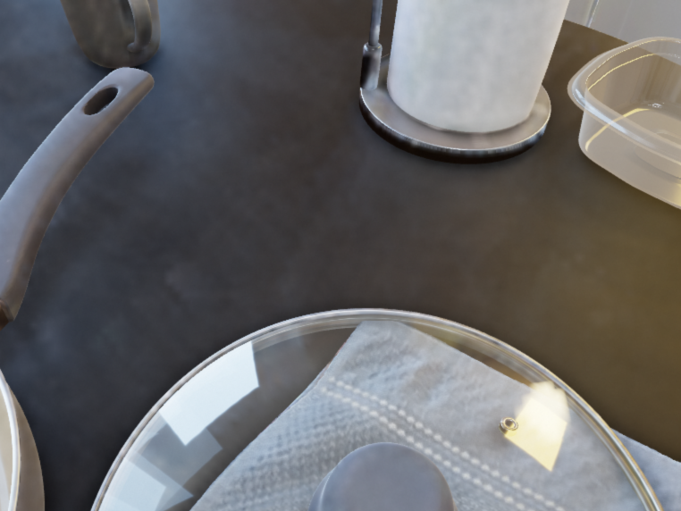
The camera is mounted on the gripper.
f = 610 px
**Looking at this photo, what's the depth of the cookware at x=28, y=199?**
approx. 12.9 in

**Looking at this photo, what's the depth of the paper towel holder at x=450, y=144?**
approx. 18.9 in

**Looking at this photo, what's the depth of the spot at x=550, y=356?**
approx. 14.2 in

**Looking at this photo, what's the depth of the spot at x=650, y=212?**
approx. 17.9 in

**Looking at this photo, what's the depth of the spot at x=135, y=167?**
approx. 18.6 in

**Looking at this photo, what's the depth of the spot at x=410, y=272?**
approx. 15.9 in

